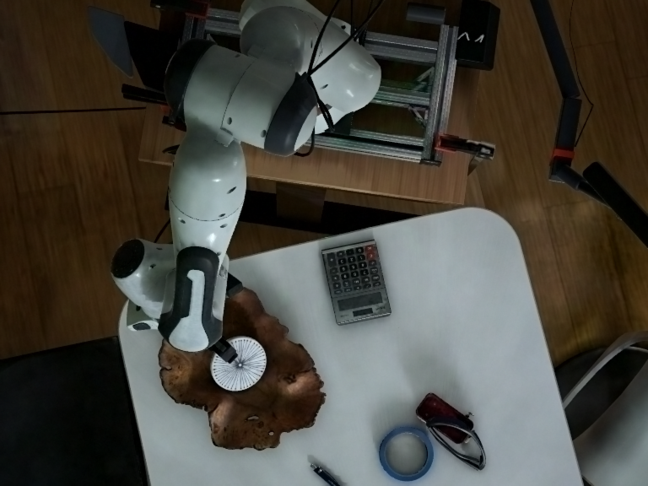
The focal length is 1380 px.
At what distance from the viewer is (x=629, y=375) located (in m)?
3.23

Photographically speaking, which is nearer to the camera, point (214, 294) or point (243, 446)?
point (214, 294)

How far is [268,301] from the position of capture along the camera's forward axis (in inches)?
99.60

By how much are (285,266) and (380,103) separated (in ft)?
1.15

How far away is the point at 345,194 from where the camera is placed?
3.30m

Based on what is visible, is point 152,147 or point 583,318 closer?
point 152,147

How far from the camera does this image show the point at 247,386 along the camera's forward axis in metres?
2.48

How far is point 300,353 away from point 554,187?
1.08m

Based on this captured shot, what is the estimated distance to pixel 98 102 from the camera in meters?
3.31

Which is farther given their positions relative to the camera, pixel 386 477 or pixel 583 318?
pixel 583 318

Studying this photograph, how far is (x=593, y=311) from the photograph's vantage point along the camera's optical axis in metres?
3.27

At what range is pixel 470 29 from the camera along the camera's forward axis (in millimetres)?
2552

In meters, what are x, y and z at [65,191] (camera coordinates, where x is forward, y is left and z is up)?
(3.278, 0.615, 0.121)

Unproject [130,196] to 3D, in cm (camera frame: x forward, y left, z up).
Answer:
(328.1, 46.1, 11.1)

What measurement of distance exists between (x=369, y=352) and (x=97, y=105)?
1.14 m

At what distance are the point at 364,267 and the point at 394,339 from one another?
14.2 cm

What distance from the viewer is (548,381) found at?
8.231 feet
